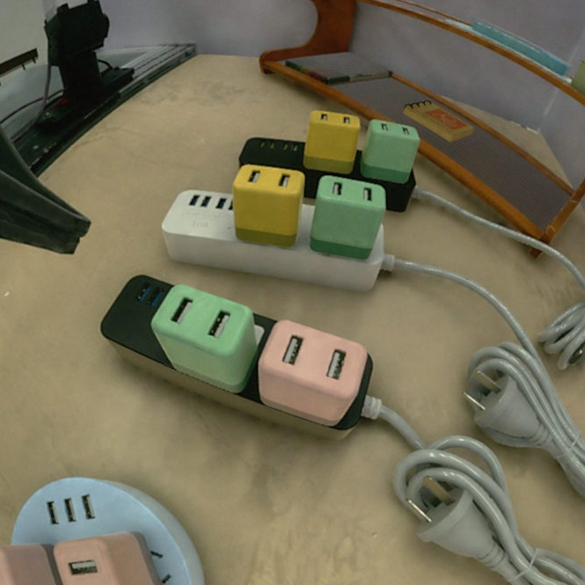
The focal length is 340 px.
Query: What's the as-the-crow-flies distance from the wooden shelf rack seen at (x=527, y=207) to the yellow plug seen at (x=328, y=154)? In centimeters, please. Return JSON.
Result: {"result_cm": 22.4}
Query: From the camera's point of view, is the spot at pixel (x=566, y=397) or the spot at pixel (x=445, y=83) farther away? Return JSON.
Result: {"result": "spot at pixel (x=445, y=83)"}
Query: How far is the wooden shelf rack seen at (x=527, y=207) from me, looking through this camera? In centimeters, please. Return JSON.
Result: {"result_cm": 29.8}
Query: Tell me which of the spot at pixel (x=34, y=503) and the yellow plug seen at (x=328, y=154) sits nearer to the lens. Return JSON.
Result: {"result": "spot at pixel (x=34, y=503)"}
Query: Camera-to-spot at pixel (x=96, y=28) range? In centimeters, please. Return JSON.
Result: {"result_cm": 31.9}
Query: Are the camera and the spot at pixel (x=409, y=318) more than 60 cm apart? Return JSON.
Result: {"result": false}
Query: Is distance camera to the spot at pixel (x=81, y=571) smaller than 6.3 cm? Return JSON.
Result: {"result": false}
